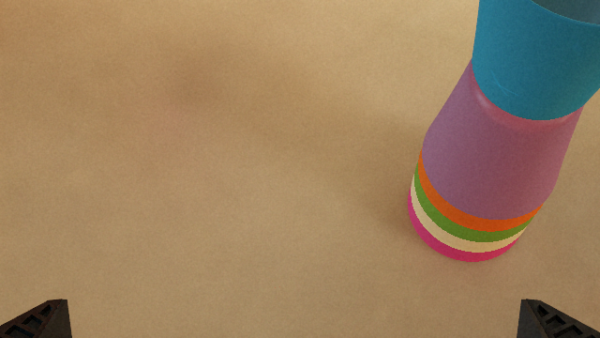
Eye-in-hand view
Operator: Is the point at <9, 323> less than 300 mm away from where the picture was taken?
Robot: Yep.
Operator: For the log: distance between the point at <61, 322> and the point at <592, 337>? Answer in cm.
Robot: 12.0 cm.
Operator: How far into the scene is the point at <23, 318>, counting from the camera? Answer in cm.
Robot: 15.8 cm.
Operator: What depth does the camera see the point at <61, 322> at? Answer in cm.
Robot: 16.2 cm.
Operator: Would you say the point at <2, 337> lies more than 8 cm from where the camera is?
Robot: Yep.
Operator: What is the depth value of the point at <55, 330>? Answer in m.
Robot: 0.159 m.
